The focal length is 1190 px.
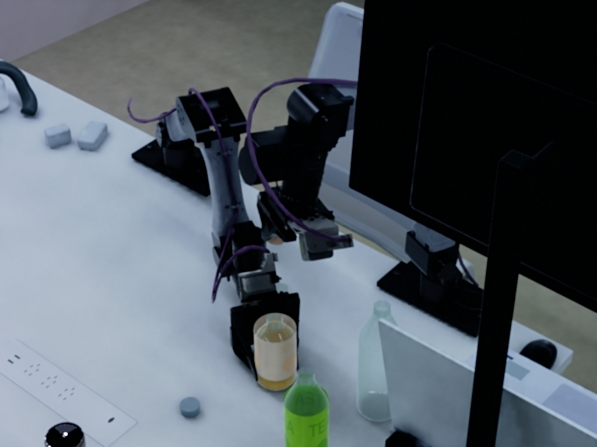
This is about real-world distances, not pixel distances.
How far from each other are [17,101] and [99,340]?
79.7 cm

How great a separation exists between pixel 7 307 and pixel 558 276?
1.10m

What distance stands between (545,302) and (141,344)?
4.898 ft

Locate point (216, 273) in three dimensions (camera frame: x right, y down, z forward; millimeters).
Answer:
(-140, 86, 2025)

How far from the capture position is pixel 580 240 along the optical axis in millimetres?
1286

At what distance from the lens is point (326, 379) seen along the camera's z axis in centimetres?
193.0

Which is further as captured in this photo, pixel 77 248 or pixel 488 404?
pixel 77 248

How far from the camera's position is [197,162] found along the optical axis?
7.779 feet

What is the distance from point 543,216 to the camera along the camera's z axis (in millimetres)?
1309

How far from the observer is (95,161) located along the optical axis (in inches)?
95.03

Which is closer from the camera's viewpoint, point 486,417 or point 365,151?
point 486,417

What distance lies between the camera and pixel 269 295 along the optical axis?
1.92 m

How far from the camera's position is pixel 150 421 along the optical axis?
73.44 inches

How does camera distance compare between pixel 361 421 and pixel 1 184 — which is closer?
pixel 361 421

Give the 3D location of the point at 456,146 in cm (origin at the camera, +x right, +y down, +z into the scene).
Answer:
(18.1, -8.8, 135.4)

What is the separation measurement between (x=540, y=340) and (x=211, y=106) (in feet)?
2.21

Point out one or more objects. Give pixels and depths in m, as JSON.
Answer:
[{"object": "small rounded block", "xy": [95, 130], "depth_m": 2.457}, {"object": "green drink bottle", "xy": [308, 421], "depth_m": 1.668}, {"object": "neck band", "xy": [27, 111], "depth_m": 2.526}, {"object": "flat white strip", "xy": [18, 367], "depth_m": 1.959}]

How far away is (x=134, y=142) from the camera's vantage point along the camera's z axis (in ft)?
8.09
